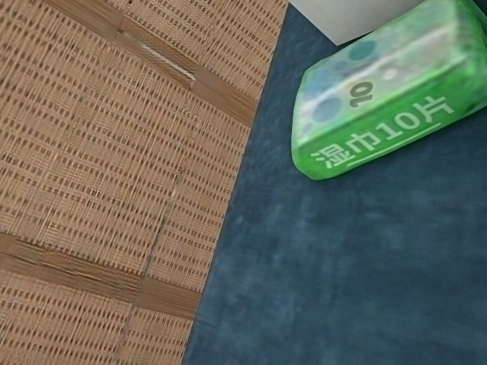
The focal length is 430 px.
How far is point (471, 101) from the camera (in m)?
0.204
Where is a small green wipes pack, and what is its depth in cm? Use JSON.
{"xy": [376, 93], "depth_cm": 22.2}
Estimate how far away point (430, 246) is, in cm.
20.0
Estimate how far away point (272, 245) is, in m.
0.277
